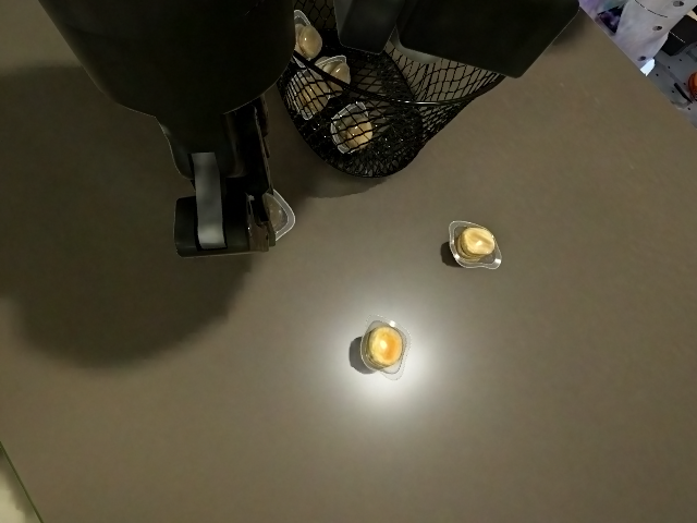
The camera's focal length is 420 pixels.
> Taking depth into account, what's the distance between the black wire mesh basket at x=416, y=105 and point x=291, y=255?
13.6 cm.
> In this picture, how far from the camera is the black wire mesh basket at x=416, y=105?
23.6 cm.
> point x=107, y=231 or point x=558, y=323 nearer to camera
Point x=107, y=231.
> Quick one: depth of point x=652, y=202?
40.1 cm.
> quick q: point x=237, y=160 under 30 cm from the cam?
Yes.
> What's the camera depth reading for point x=291, y=255?
30.8 cm.
